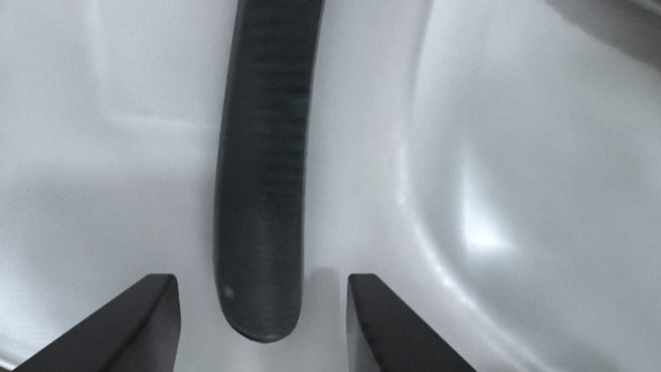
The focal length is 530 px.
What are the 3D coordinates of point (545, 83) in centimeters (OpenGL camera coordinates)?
(6.9, 3.3, -17.3)

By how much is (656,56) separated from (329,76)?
0.145 m

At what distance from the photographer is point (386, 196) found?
95mm

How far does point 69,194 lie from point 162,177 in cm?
2.2

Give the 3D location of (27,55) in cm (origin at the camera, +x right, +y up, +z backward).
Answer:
(-5.8, 2.5, -9.7)

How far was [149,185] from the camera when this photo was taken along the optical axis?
10.1 cm

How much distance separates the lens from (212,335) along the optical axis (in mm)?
111

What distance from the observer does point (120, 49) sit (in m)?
0.093

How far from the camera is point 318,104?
90 millimetres

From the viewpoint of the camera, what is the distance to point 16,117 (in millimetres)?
102

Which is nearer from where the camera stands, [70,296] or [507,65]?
[70,296]

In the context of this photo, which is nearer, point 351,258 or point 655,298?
point 351,258

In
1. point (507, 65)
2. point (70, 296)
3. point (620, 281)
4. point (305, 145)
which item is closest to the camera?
point (305, 145)

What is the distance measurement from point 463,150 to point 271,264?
0.222ft

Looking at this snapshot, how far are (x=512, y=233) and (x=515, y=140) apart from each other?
0.036 meters

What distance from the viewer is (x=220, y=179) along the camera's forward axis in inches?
3.58

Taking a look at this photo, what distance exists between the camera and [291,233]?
0.092m

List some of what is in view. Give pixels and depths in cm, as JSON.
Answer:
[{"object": "long slim black utensil", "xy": [259, 162], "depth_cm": 8.8}]
